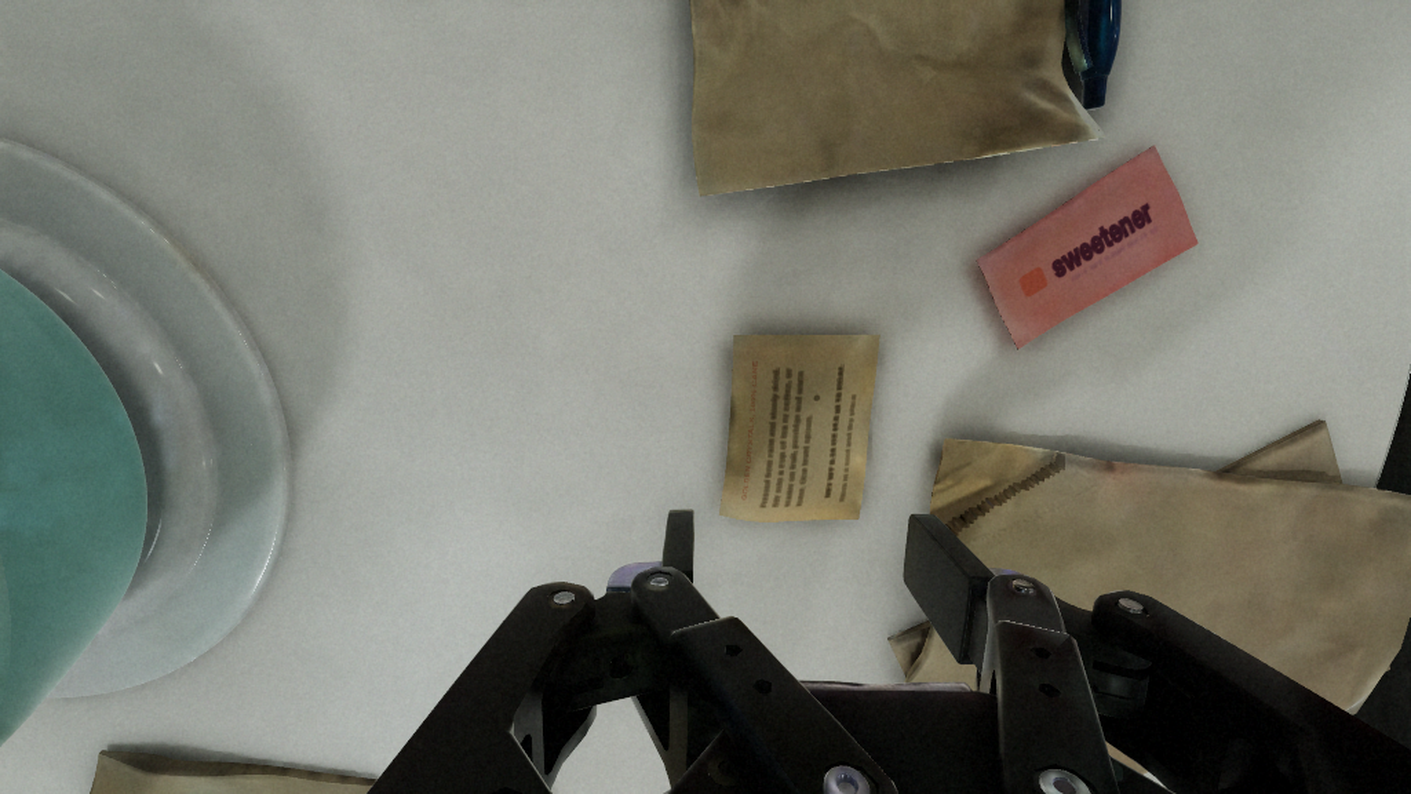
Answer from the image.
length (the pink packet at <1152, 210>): 6.3 cm
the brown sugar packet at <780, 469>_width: 4.5 cm
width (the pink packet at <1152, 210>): 3.3 cm
